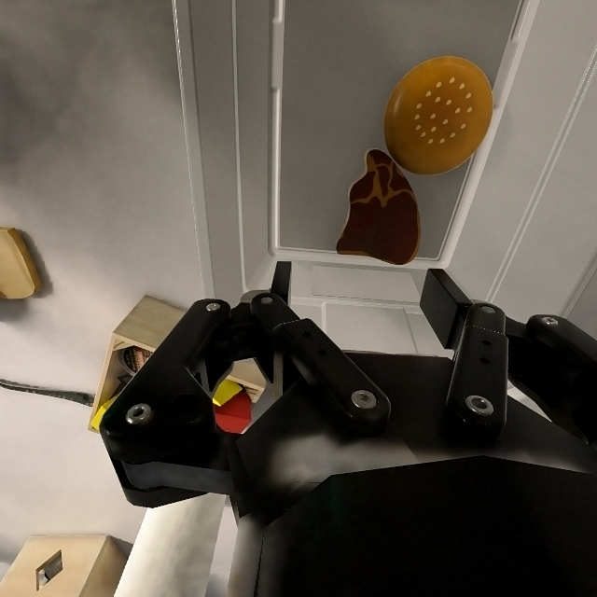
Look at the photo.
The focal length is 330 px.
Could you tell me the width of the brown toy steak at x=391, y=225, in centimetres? About 5.6 cm.
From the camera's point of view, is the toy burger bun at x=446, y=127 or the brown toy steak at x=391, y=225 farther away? The brown toy steak.
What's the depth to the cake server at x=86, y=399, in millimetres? About 384 mm.
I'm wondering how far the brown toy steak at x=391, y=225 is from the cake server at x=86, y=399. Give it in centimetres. About 38.4 cm.
